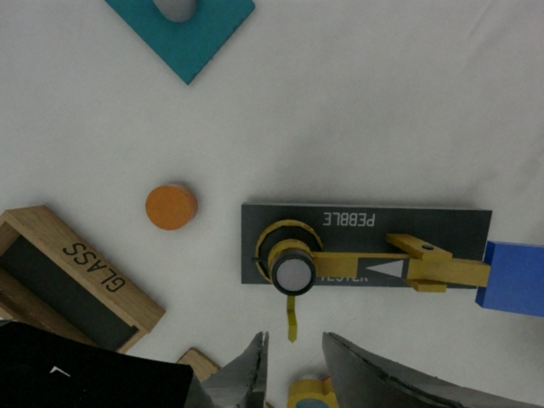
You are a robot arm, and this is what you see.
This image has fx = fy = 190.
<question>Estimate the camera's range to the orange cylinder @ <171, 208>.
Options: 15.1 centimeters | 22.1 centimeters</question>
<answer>15.1 centimeters</answer>
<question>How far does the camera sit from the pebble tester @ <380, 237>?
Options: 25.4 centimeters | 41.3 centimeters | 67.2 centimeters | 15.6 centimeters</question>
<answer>15.6 centimeters</answer>
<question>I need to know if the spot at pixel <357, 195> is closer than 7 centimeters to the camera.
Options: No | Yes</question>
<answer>No</answer>
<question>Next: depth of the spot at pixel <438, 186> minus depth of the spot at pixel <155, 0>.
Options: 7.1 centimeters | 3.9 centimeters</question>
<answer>3.9 centimeters</answer>
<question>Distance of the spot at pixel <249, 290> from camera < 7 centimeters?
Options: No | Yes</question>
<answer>No</answer>
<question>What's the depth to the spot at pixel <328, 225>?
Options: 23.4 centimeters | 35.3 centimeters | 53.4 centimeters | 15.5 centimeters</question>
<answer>15.5 centimeters</answer>
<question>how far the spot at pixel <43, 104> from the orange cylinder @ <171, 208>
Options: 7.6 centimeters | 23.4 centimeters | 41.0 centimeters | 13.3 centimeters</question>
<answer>13.3 centimeters</answer>
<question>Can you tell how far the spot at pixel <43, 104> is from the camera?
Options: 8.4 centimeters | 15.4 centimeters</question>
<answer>15.4 centimeters</answer>
